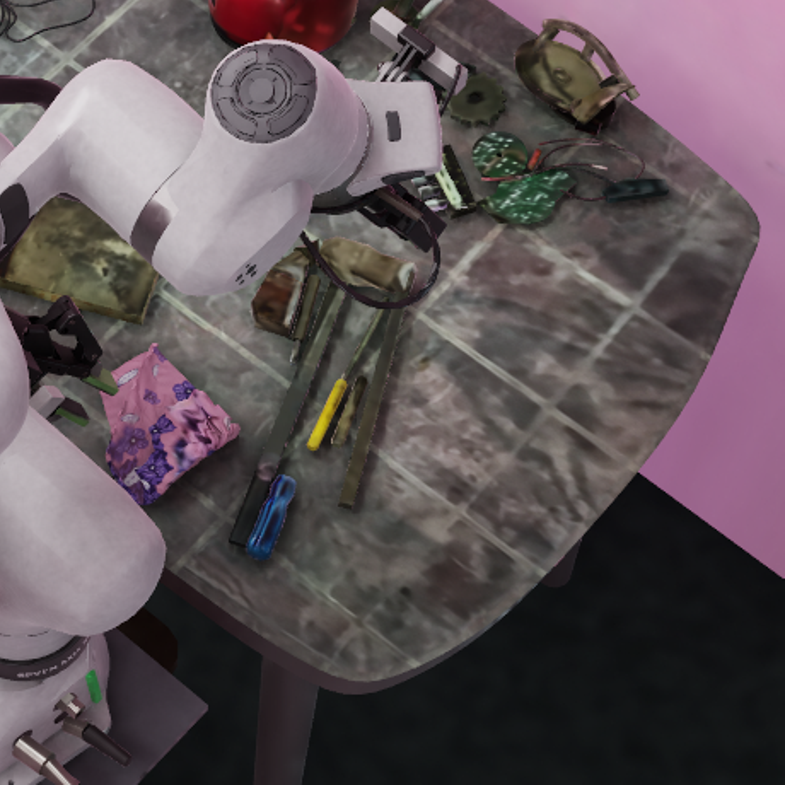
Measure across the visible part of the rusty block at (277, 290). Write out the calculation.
Physical size ≈ 7.9 cm
Endpoints: (266, 331), (288, 254)
Apparent size = √((288 − 266)² + (331 − 254)²) = 80 px
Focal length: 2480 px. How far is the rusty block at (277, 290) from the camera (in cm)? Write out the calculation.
Distance = focal length × physical size / apparent size = 2480 × 7.9 / 80 = 244.9 cm
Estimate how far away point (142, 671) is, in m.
2.128
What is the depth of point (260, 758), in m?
2.545
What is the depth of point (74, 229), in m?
2.351
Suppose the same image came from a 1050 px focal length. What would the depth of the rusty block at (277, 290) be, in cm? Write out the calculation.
Distance = focal length × physical size / apparent size = 1050 × 7.9 / 80 = 103.7 cm
